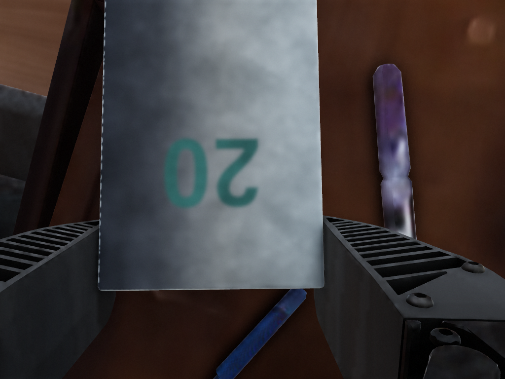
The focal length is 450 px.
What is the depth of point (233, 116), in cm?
11.4
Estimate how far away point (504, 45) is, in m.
0.223
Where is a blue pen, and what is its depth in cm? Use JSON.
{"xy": [291, 298], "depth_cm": 20.2}
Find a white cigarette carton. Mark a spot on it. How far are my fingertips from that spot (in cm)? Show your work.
Where the fingertips would meet: at (216, 257), depth ≈ 12.9 cm
White cigarette carton: at (189, 219), depth ≈ 11.1 cm
Forward = object depth − fingertip depth = 11.1 − 12.9 = -1.8 cm
Right of the fingertips ≈ -0.5 cm
Down from the fingertips ≈ -1.2 cm
Total distance = √(forward² + right² + down²) = √((-1.8)² + (-0.5)² + (-1.2)²) = 2.2 cm
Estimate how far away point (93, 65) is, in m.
0.271
